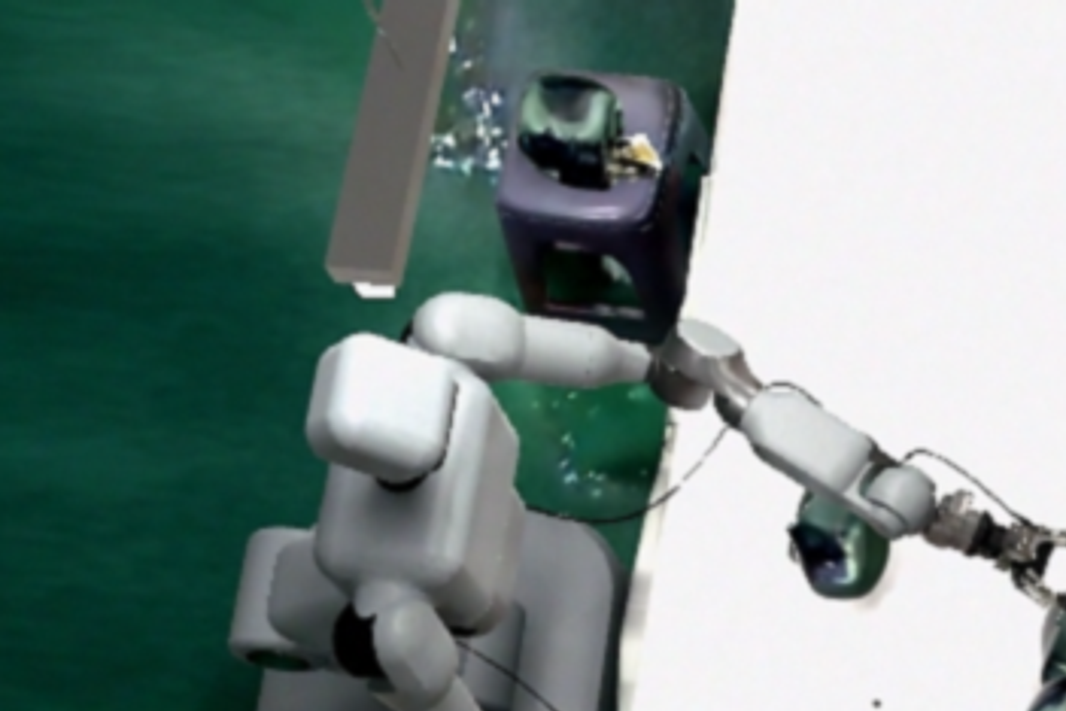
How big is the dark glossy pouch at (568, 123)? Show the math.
Actual size ~ 21.5 cm
Endpoints: (536, 79), (613, 184)
Size in the image = sqrt((613 - 536)**2 + (184 - 79)**2) = 130 px
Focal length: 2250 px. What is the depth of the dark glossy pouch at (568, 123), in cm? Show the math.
Depth = focal length * actual size / size in the image = 2250 * 21.5 / 130 = 372.1 cm
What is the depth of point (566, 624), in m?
3.74
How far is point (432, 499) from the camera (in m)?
2.84
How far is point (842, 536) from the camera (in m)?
3.20
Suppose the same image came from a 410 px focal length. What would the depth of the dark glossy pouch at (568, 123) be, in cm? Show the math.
Depth = focal length * actual size / size in the image = 410 * 21.5 / 130 = 67.8 cm
